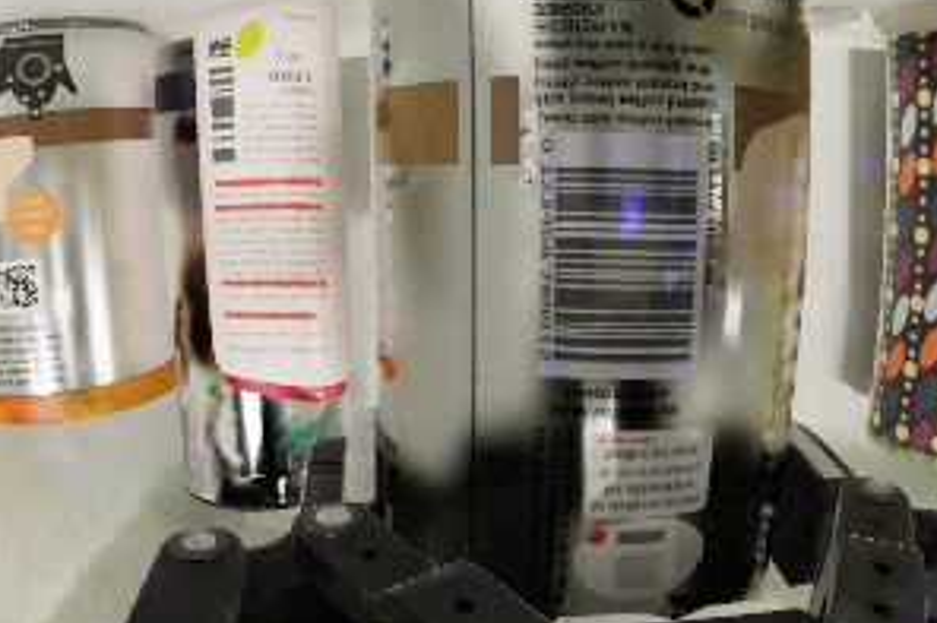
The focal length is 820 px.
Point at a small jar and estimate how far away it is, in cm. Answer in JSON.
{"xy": [280, 248], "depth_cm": 23.0}
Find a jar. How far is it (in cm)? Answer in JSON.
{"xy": [80, 185], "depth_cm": 21.3}
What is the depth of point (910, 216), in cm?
23.7
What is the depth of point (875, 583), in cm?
8.4
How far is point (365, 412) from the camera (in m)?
0.15
